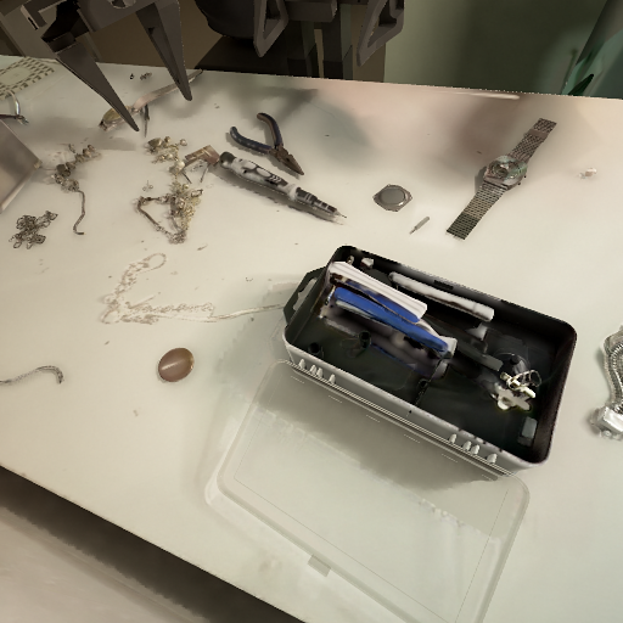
The 3D distance between the white rod at (482,309) and the charm bracelet at (181,205) comes to 0.295 metres.
Along the camera's viewing axis, the white rod at (482,309) is 0.223 metres out.
Comparing the charm bracelet at (181,205) and the blue flat strip at (433,340), the smaller distance from the camera belongs to the blue flat strip.
The distance between the lens and the silver watch at (495,183) is 0.318 metres.
The distance from the camera to the spot at (158,147) comes out to 0.410 metres.
Measured from the camera, the spot at (450,321) is 0.236 metres away.
The distance from the camera to the spot at (343,10) exceeds that to the spot at (178,152) by 0.347 metres.
Checking the spot at (172,236) against the spot at (523,329), the one with less depth is the spot at (523,329).
